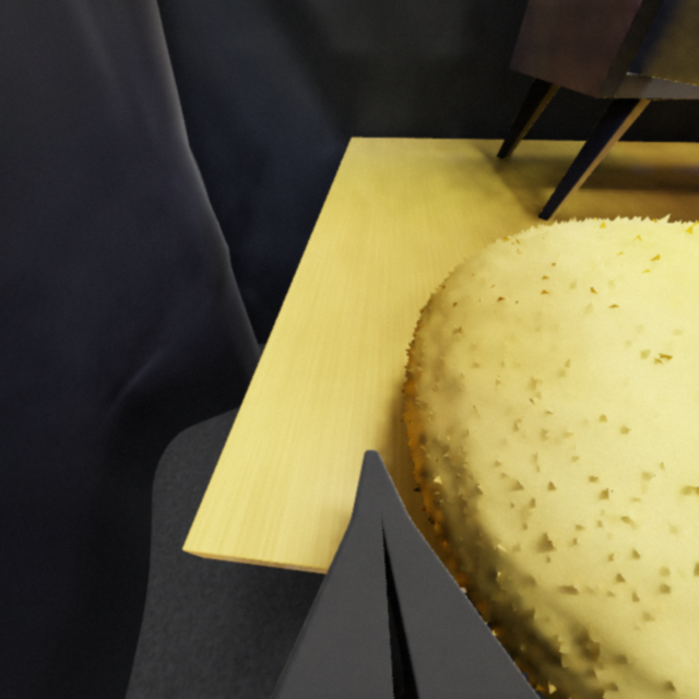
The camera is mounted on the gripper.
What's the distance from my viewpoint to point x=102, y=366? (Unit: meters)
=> About 0.58 meters.
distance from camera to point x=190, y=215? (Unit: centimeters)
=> It's roughly 51 centimeters from the lens.
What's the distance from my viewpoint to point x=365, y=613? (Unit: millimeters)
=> It's about 53 millimeters away.
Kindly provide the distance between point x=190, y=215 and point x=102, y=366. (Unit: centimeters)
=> My estimate is 36 centimeters.
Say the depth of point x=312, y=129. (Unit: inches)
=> I'd say 25 inches.
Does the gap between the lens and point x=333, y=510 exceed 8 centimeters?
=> yep
